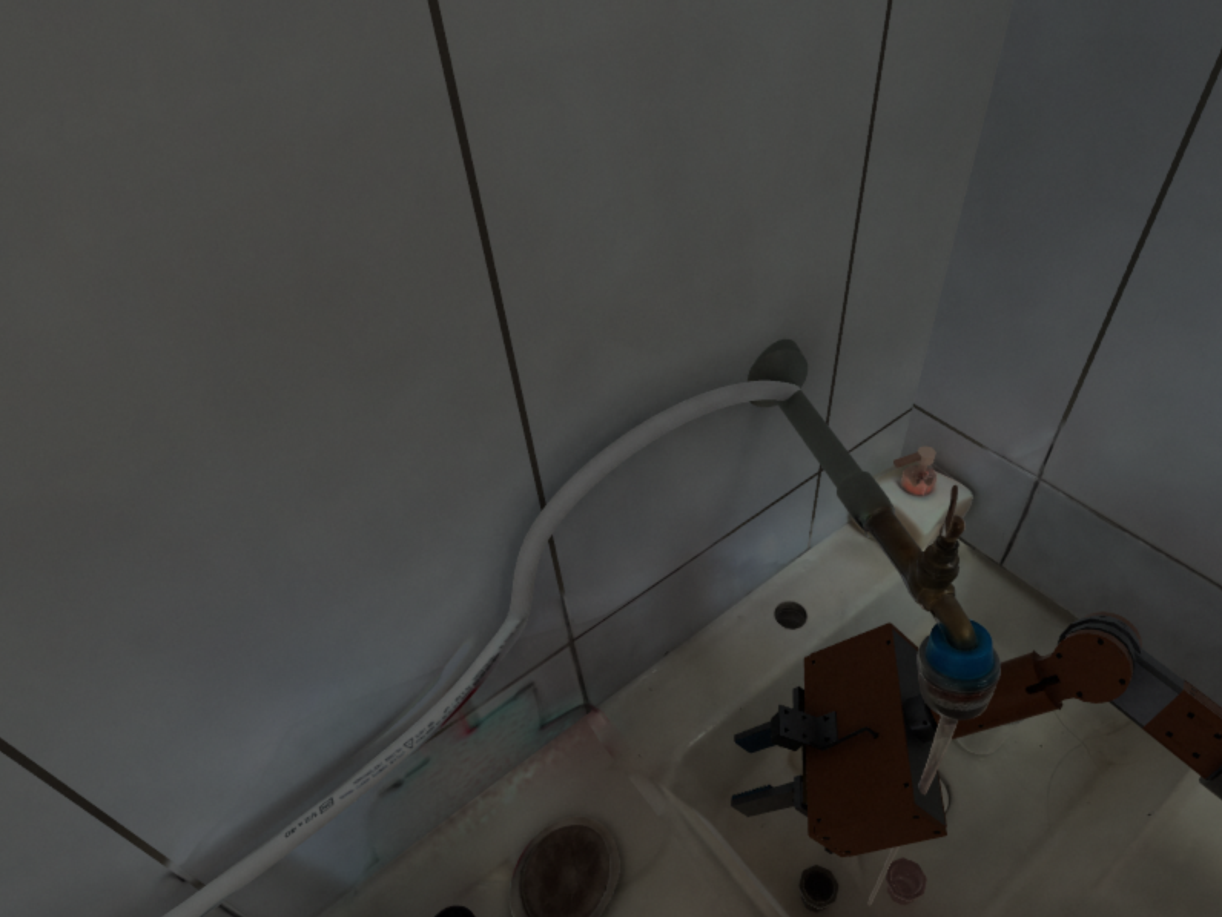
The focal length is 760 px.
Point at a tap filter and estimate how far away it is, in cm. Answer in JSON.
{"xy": [969, 678], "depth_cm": 43.1}
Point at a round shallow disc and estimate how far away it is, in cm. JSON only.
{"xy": [553, 891], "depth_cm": 62.7}
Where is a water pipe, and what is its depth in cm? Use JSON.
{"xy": [874, 504], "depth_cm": 49.7}
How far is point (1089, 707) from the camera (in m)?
0.816
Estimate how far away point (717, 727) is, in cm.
73.6
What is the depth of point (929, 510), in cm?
79.0
